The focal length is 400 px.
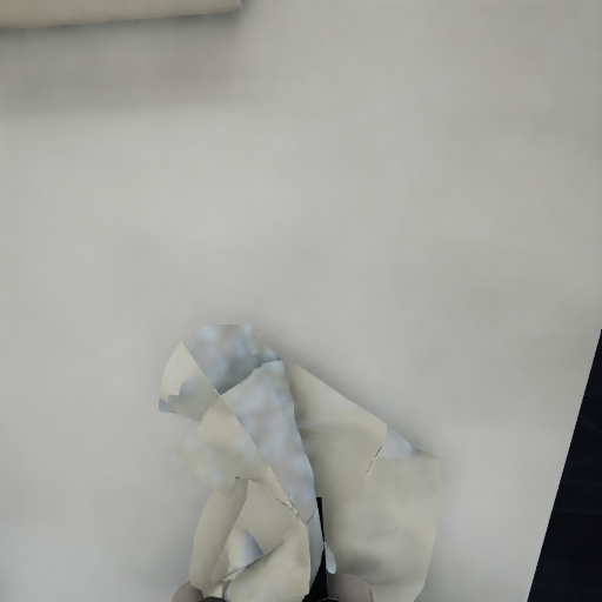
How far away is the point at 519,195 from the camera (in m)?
0.145

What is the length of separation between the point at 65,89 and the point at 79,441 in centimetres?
13.6

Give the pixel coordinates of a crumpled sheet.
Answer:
(252, 412)

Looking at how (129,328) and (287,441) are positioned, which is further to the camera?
(129,328)

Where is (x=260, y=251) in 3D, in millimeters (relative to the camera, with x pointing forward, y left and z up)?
(151, 15, 19)

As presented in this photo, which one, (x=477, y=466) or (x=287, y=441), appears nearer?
(x=287, y=441)

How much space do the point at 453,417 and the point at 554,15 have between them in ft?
0.487

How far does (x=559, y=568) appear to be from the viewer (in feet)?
3.385

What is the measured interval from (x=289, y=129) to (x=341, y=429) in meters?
0.107

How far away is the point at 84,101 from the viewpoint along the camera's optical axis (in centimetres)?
14.2

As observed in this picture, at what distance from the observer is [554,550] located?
102.3 cm

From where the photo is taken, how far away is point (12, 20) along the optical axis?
0.132 metres

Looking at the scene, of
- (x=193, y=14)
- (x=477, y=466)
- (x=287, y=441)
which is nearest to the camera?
(x=287, y=441)

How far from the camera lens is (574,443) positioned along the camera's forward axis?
3.177 feet

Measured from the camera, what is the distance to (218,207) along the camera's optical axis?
14.8 centimetres

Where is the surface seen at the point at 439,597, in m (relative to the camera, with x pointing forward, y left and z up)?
(0.177, -0.061, -0.132)

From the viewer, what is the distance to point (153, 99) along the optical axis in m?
0.142

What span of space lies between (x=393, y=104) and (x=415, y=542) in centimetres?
15.5
